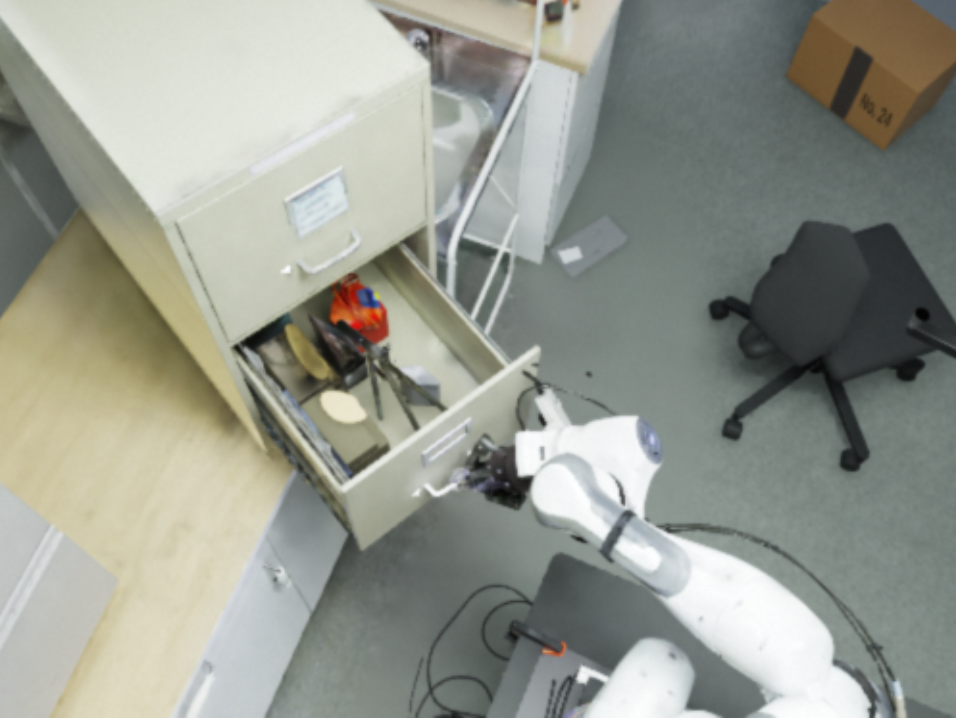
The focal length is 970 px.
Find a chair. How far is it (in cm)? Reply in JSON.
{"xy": [797, 312], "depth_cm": 238.8}
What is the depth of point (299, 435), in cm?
145.6
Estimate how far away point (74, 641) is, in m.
1.49
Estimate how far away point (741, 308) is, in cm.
293.1
